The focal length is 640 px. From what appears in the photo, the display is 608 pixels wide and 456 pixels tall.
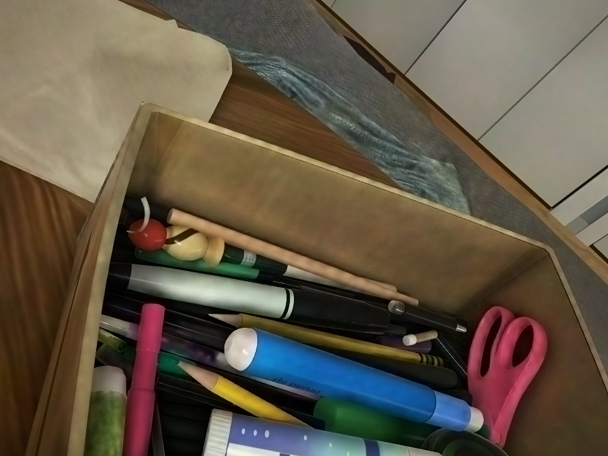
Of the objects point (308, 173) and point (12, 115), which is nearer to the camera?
point (308, 173)

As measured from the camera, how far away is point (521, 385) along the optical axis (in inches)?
12.51

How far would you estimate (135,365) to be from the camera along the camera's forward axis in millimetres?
241

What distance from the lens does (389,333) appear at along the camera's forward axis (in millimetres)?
328

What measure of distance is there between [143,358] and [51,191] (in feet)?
0.433

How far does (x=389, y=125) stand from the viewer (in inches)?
51.67

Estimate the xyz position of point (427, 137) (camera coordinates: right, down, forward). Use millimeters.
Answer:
(262, -192, 1365)

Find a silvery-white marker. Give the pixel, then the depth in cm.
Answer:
(218, 295), 28.0 cm

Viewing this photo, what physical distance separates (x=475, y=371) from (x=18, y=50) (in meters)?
0.318

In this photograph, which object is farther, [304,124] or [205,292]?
[304,124]

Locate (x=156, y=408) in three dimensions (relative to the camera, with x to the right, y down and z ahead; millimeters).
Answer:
(-56, 69, 244)

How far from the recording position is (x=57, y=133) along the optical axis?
35.2 cm

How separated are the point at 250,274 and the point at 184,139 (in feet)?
0.254

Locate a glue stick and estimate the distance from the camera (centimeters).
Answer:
[273, 450], 23.5 centimeters

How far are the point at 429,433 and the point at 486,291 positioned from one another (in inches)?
3.79

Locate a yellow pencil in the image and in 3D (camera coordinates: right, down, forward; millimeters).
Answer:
(254,408), at (-19, 70, 246)

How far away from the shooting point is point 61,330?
0.848ft

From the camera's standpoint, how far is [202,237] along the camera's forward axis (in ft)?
0.944

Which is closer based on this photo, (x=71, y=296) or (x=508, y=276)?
(x=71, y=296)

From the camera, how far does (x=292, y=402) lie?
11.05 inches
